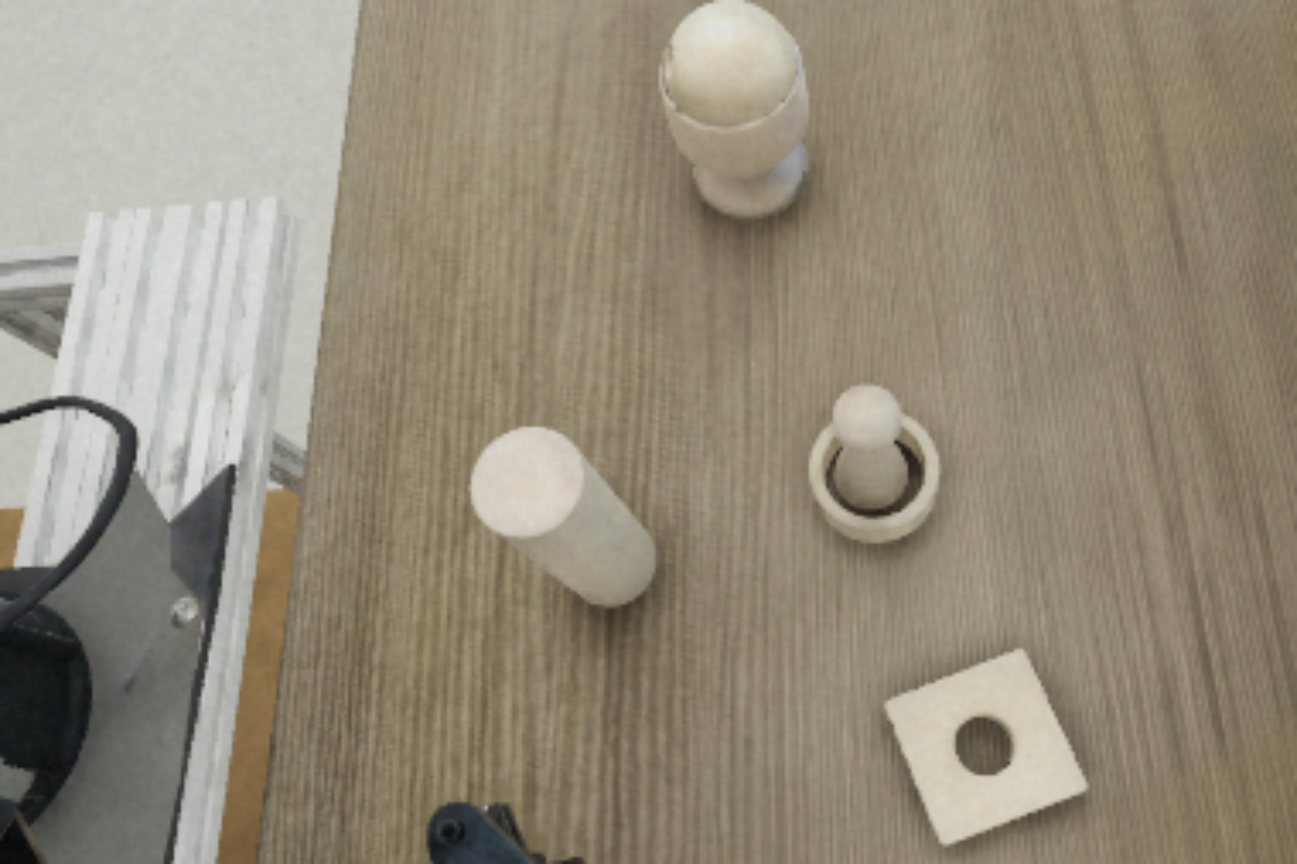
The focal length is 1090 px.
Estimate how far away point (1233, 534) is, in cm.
34.3
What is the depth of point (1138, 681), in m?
0.331
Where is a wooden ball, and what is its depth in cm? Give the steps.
Pixel: (711, 80)
Edge pixels: (666, 63), (797, 63)
Apparent size = 797 - 666 = 131 px
Actual size ≈ 4.1 cm
Depth = focal length · actual size / apparent size = 1090 · 4.1 / 131 = 34.1 cm
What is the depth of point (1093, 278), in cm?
37.9
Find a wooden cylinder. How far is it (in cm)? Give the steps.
Pixel: (564, 537)
Edge pixels: (527, 556), (603, 480)
Apparent size = √((603 - 527)² + (556 - 480)²) = 107 px
Actual size ≈ 2.8 cm
Depth = focal length · actual size / apparent size = 1090 · 2.8 / 107 = 28.5 cm
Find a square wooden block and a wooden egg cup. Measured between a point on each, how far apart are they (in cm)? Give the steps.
Square wooden block: pixel (1052, 780), depth ≈ 31.2 cm
Wooden egg cup: pixel (759, 155), depth ≈ 35.8 cm
Difference across the image ≈ 20.8 cm
Depth difference = 35.8 - 31.2 = 4.6 cm
Total distance = √(difference across the image² + depth difference²) = √(20.8² + 4.6²) = 21.3 cm
